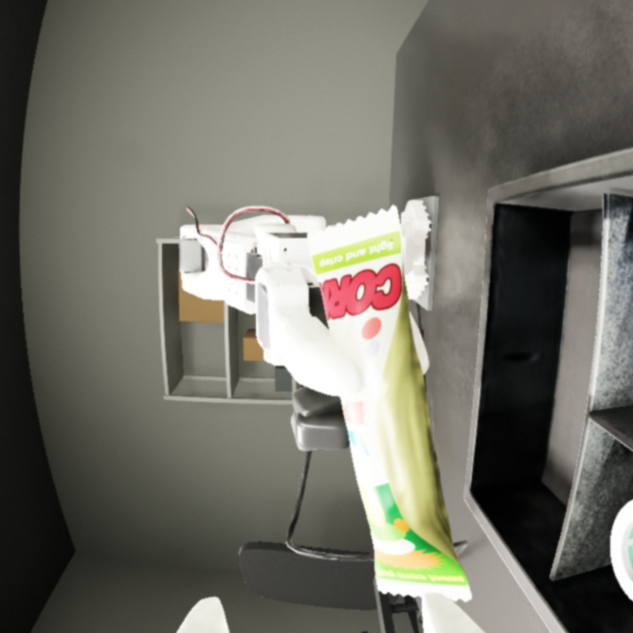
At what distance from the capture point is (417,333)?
175 millimetres

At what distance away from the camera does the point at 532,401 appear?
0.694 ft

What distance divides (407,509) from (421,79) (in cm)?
51.5

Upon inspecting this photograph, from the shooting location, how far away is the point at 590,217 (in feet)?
0.58

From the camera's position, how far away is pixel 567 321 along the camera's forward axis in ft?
0.66

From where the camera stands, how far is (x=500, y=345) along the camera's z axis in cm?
20.7

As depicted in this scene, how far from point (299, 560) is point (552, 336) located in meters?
1.34

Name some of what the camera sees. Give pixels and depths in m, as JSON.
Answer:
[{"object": "snack bar", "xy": [406, 511], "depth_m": 0.148}]

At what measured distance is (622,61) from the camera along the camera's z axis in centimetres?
14.2

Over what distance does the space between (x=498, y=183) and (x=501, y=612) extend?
0.31m

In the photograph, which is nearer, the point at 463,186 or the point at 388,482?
the point at 388,482

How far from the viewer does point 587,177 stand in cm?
11.8

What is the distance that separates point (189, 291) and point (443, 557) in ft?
1.04

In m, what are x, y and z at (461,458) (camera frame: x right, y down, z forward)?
(0.122, 0.123, 0.358)

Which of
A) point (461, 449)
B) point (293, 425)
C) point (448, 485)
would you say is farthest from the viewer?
point (448, 485)

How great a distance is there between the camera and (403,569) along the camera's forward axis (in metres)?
0.16

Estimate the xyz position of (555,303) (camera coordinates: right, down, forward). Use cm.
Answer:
(11.9, -0.5, 20.3)

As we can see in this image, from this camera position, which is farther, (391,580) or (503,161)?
(503,161)
